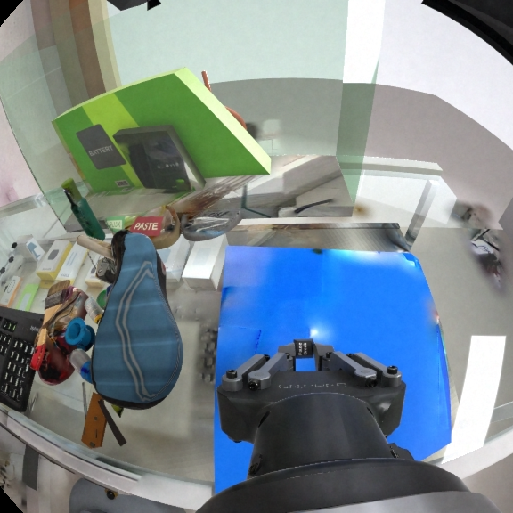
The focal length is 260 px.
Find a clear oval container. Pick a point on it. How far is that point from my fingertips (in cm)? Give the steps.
Where the fingertips would meet: pixel (303, 343), depth ≈ 22.4 cm
Clear oval container: pixel (208, 223), depth ≈ 38.0 cm
Forward = object depth − fingertip depth = 38.0 − 22.4 = 15.6 cm
Right of the fingertips ≈ -13.9 cm
Down from the fingertips ≈ -13.0 cm
Distance = √(forward² + right² + down²) = √(15.6² + (-13.9)² + (-13.0)²) = 24.6 cm
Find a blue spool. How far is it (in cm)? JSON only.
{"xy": [82, 337], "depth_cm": 23.7}
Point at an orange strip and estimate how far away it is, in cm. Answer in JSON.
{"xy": [93, 432], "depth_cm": 18.0}
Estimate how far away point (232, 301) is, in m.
0.304
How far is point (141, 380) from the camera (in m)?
0.204
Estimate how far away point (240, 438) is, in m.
0.093
